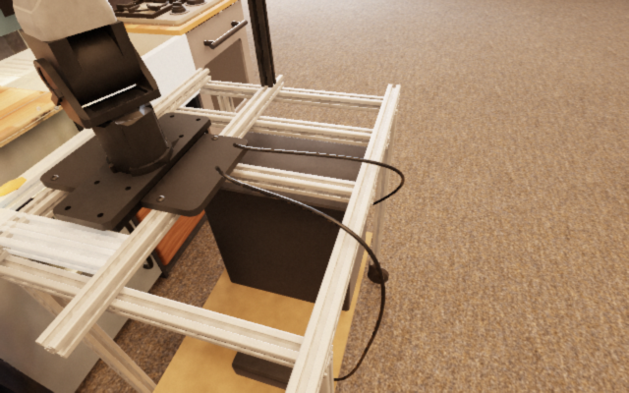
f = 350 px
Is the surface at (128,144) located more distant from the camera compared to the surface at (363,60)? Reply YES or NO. NO
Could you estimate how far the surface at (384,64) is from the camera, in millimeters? Approx. 1901 mm
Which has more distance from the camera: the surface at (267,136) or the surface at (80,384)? The surface at (80,384)
